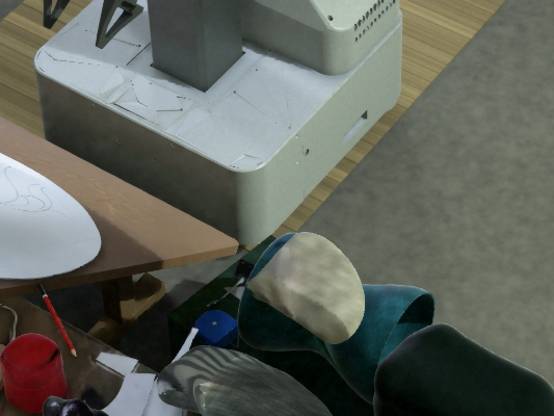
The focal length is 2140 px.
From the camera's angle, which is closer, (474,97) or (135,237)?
(135,237)

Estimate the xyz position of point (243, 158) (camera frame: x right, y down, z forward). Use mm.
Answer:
(-56, -83, 3619)

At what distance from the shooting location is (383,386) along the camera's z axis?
124.85 inches

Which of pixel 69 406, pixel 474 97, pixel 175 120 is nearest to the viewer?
pixel 69 406

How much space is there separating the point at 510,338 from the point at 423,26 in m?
0.786

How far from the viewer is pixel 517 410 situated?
10.210 ft

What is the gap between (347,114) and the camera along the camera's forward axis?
380.5 cm

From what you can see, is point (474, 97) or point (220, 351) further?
point (474, 97)

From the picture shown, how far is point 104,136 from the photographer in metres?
3.775

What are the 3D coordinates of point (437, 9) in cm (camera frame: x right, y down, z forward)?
(31.4, -38.9, 421.1)

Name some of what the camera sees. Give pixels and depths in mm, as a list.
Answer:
- small white paper offcut (116, 365): 3010 mm
- red jar (30, 404): 2944 mm

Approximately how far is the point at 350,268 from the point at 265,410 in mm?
445

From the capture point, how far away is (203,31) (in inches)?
143.05

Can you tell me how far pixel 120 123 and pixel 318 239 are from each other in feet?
1.850

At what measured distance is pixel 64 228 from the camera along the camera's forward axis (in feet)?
11.010

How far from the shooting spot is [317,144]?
3750 mm

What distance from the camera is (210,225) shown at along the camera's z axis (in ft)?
12.302

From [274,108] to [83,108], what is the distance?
0.341 m
